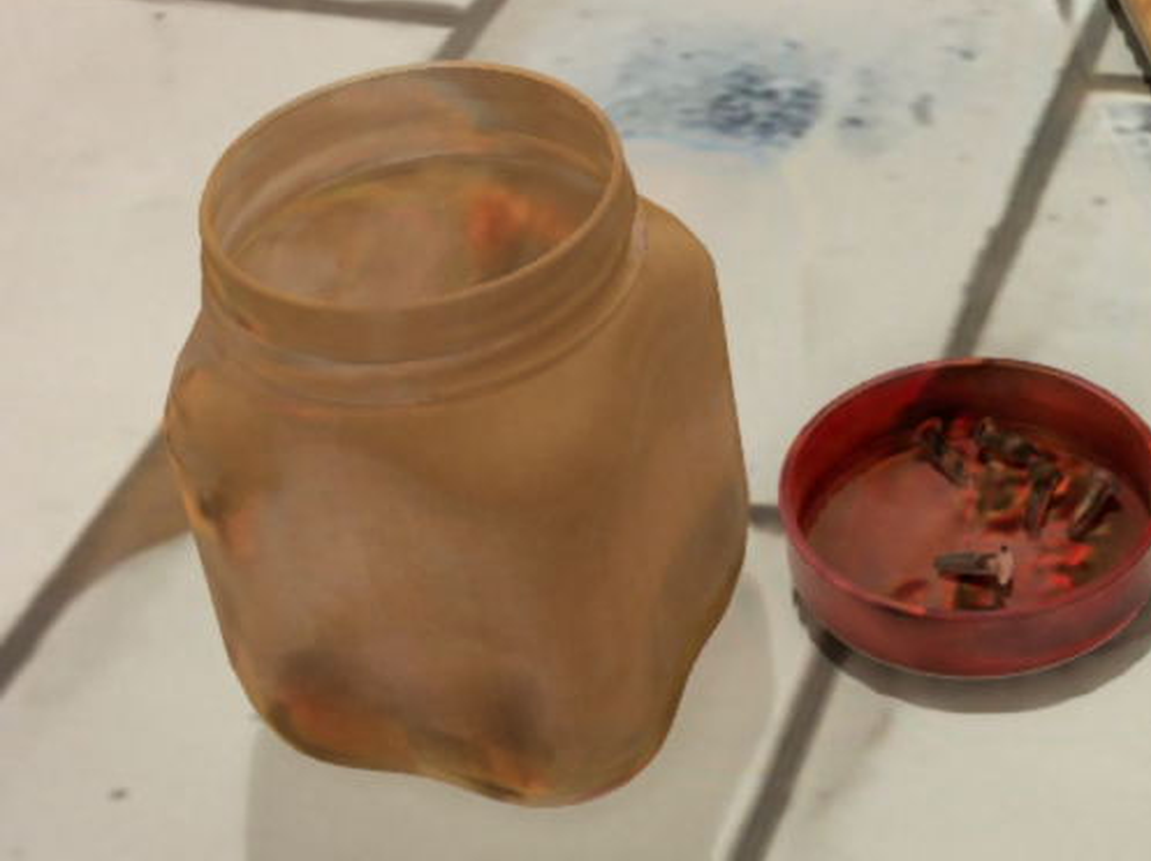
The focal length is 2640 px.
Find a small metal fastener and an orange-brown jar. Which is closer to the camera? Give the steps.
Small metal fastener: at (929, 436), depth ≈ 45.0 cm
Orange-brown jar: at (568, 454), depth ≈ 35.7 cm
Depths: 35.7 < 45.0
Closer: orange-brown jar
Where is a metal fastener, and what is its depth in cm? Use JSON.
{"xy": [978, 558], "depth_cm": 42.7}
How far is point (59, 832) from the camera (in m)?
0.407
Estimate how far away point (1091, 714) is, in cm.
40.8
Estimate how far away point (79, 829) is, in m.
0.407
